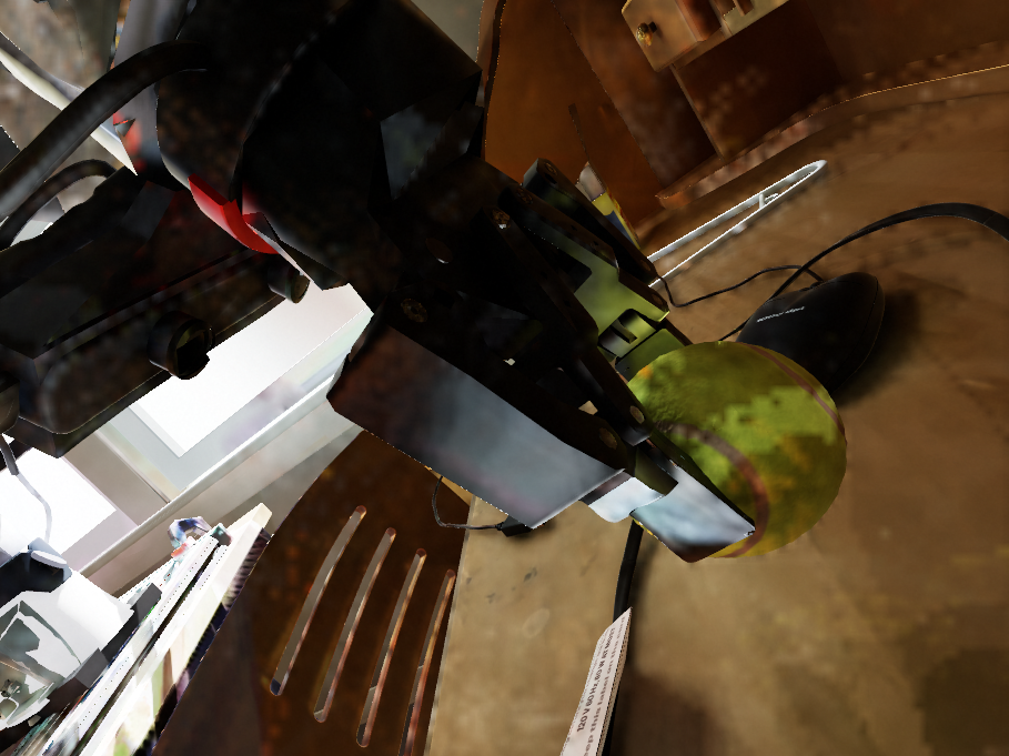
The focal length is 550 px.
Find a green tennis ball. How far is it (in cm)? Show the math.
Position in the image: (797, 433)
Opposite edges: (705, 342), (798, 537)
Size in the image = sqrt((798 - 705)**2 + (537 - 342)**2) = 216 px
Real size ~ 5.6 cm
Distance = focal length * real size / size in the image = 550 * 5.6 / 216 = 14.3 cm
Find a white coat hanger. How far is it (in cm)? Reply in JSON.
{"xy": [824, 164], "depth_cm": 49.2}
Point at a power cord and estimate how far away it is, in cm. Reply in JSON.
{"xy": [588, 727], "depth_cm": 16.9}
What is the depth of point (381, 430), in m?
0.12
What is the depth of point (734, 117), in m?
0.67
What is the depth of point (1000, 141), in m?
0.34
